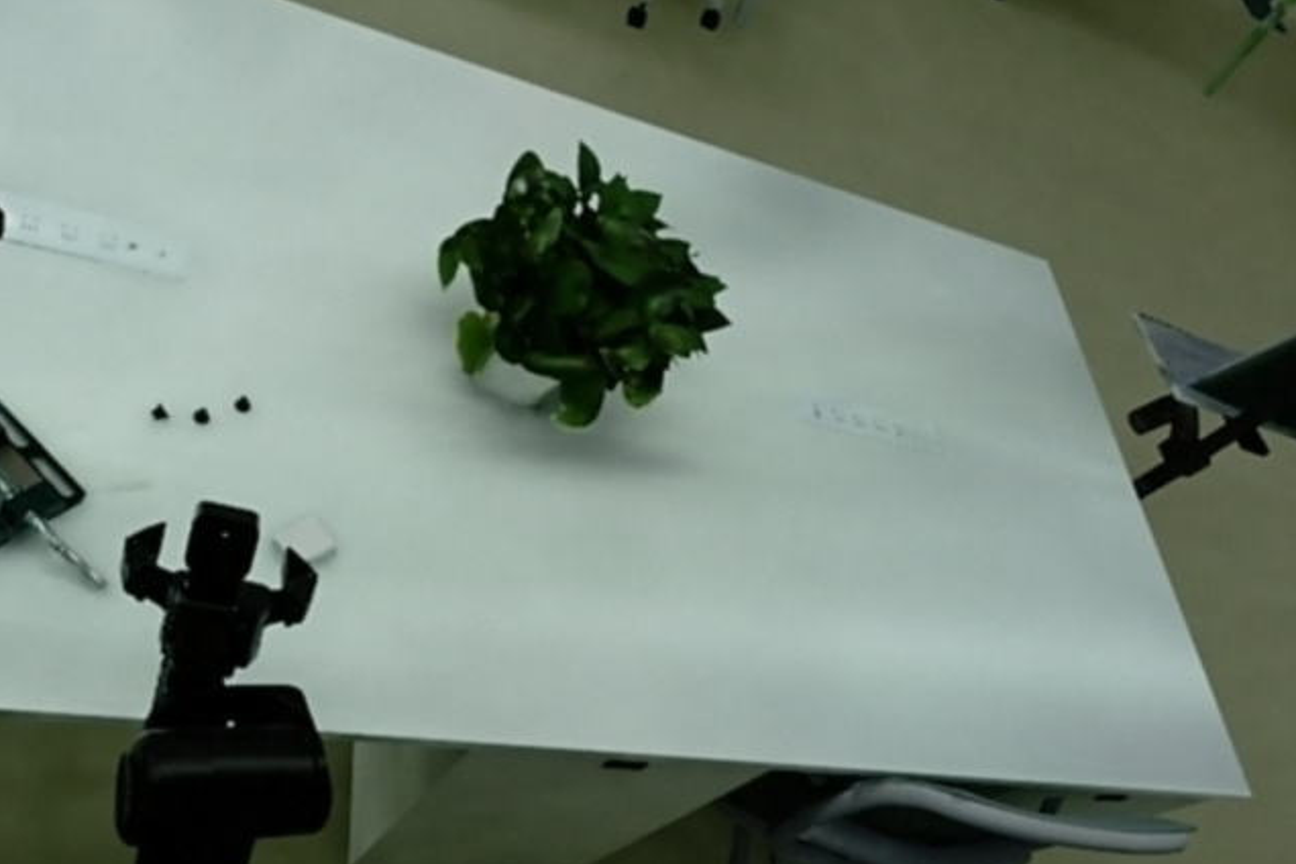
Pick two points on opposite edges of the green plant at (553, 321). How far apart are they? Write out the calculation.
True size ≈ 33.8 cm
Endpoints: (486, 395), (660, 204)
Apparent size = √((660 − 486)² + (395 − 204)²) = 258 px
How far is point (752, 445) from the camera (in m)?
1.537
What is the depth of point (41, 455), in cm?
106.4
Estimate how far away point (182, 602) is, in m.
0.752
